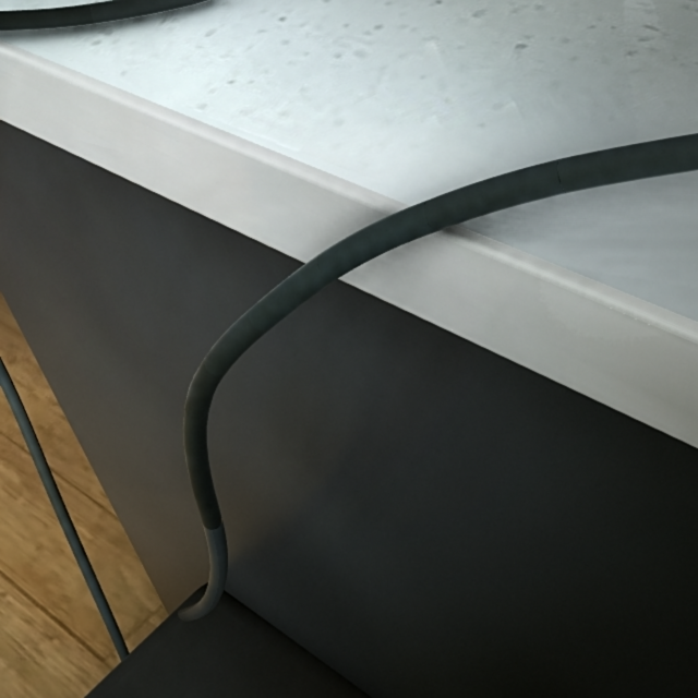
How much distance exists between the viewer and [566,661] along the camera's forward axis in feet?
1.55

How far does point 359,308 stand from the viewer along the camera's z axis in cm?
41.0

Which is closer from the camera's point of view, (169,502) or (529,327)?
(529,327)

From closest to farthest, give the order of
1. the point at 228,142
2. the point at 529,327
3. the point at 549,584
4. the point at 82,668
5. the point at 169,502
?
the point at 529,327
the point at 228,142
the point at 549,584
the point at 169,502
the point at 82,668

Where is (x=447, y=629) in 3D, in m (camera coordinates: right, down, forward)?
(0.043, 0.121, 0.536)

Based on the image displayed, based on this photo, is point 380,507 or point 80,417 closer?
point 380,507

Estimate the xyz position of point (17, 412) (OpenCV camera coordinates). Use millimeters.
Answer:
(-270, 52, 1013)

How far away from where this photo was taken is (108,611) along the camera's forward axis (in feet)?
3.65

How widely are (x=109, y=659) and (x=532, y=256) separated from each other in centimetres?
116.4

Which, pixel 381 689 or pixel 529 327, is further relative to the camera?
pixel 381 689

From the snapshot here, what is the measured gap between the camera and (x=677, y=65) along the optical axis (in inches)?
13.69

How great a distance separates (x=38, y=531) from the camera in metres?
1.52

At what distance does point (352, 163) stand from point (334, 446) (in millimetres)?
177

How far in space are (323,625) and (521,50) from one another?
14.80 inches

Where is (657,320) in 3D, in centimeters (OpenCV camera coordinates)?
(6.9, -0.7, 27.9)

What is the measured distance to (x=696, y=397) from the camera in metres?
0.29

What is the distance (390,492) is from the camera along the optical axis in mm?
486

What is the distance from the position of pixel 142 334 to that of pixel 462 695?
0.730 ft

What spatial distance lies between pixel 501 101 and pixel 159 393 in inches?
11.81

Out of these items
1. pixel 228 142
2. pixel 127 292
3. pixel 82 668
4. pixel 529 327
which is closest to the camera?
pixel 529 327

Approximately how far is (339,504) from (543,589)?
0.12 meters

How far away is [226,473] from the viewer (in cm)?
61.1

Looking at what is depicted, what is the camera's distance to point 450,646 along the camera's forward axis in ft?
1.79
